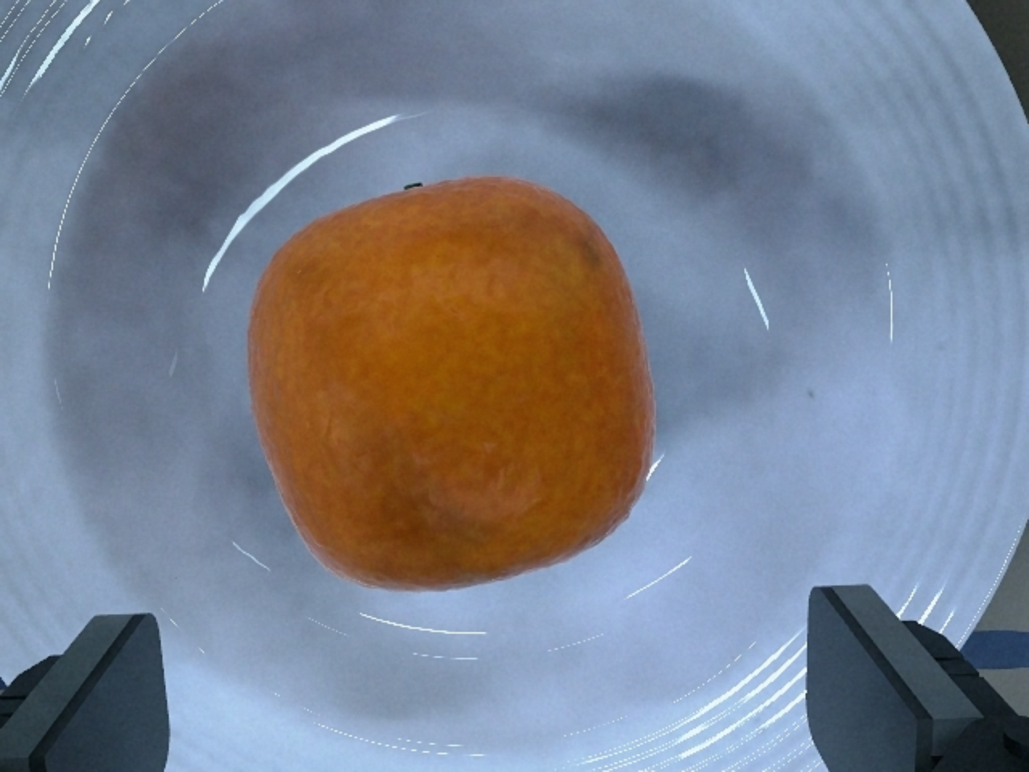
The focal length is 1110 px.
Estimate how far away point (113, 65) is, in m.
0.198
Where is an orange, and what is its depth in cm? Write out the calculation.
Position in the image: (450, 412)
Edges: (398, 191), (504, 580)
Apparent size = √((504 − 398)² + (580 − 191)²) = 403 px
Physical size ≈ 6.5 cm
Depth = focal length × physical size / apparent size = 1110 × 6.5 / 403 = 17.9 cm
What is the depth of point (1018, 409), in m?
0.210
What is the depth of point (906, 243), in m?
0.207
